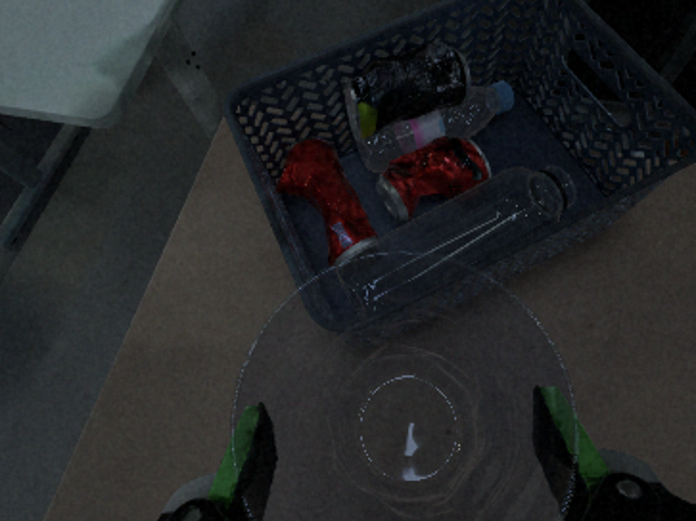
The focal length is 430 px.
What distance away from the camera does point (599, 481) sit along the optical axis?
10.2 cm

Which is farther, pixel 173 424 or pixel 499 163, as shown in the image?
pixel 499 163

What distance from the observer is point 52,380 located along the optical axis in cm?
134.8

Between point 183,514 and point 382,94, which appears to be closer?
point 183,514

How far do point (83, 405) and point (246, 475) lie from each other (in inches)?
56.26

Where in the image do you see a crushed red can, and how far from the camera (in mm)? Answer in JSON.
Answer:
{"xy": [445, 177], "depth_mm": 398}

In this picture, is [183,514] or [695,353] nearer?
[183,514]

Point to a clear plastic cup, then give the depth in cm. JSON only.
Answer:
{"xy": [426, 380], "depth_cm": 23.1}

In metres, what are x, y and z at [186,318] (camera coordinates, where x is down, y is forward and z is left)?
(0.053, 0.423, 0.148)

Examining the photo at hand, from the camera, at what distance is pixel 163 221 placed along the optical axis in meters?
1.515

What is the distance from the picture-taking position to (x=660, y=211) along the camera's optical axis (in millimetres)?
398

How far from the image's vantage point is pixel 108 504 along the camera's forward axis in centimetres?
36.9

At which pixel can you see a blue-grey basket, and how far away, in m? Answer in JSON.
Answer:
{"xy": [528, 127], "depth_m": 0.452}

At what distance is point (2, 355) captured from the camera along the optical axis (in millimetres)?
1402

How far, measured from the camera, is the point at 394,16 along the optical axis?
1.760 meters

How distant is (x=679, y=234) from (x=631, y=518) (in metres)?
0.402

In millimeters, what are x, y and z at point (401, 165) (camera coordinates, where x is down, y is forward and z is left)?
(-92, 407, -54)

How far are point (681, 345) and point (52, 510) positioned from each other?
0.540 m

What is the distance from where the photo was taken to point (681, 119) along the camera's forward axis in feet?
0.973

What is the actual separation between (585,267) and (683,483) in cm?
18.3
